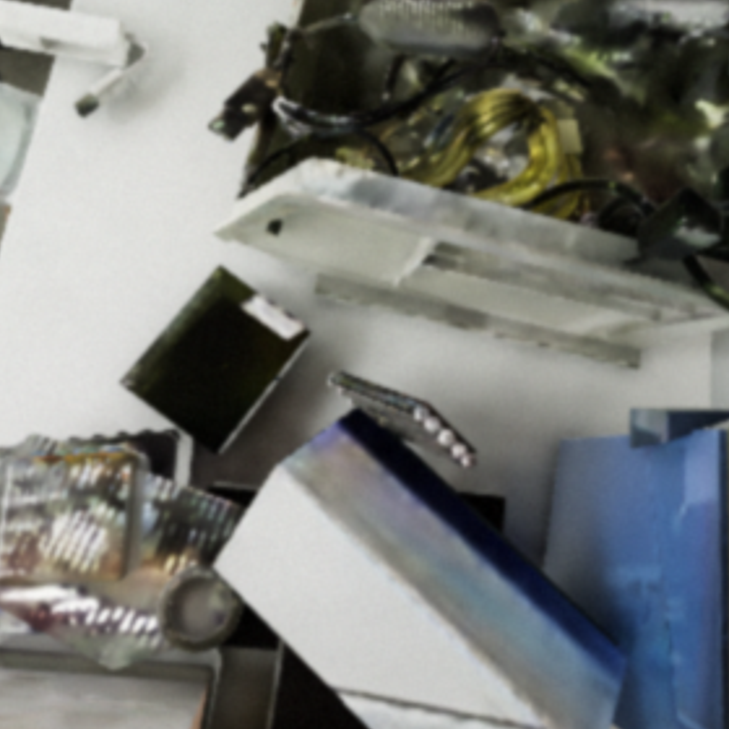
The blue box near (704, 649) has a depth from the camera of 265 mm.
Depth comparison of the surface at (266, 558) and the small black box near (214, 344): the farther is the small black box near (214, 344).
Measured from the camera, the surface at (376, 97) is 398 mm away.
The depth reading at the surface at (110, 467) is 330 mm.
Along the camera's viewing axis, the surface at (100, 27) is 414 mm out.
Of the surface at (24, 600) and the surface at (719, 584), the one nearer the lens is the surface at (719, 584).
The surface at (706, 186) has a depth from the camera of 342 mm.
